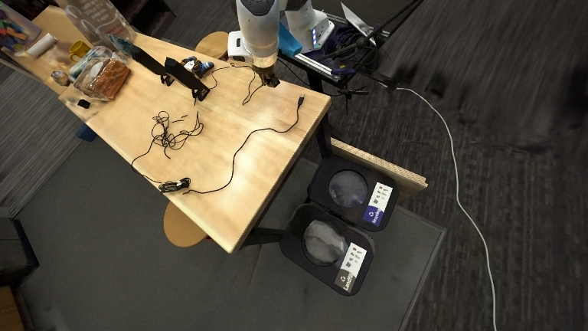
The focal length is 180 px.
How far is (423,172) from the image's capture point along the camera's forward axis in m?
1.367

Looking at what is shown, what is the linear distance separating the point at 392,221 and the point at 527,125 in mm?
1173

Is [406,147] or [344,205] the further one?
[406,147]

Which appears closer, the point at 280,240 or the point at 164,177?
the point at 164,177

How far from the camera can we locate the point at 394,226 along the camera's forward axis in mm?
1295

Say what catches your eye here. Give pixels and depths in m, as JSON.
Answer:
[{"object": "brown bread", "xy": [93, 84], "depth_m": 0.885}, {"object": "bin", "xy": [315, 240], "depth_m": 0.898}]

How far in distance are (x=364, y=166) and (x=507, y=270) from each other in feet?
3.541

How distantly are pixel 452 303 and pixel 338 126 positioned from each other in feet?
4.617

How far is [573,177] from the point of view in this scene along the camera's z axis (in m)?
1.146

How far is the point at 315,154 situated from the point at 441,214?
3.272 feet

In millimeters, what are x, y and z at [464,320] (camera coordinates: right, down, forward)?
(977, 889, 1054)

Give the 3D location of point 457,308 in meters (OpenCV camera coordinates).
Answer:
(0.958, 0.837, 1.078)

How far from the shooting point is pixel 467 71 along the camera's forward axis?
1.541 meters

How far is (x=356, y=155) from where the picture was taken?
36.13 inches

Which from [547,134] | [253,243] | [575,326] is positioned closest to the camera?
[253,243]

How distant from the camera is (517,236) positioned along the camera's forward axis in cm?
111.8

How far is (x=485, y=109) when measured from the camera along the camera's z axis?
1406 millimetres

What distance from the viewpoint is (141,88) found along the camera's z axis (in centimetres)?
92.7
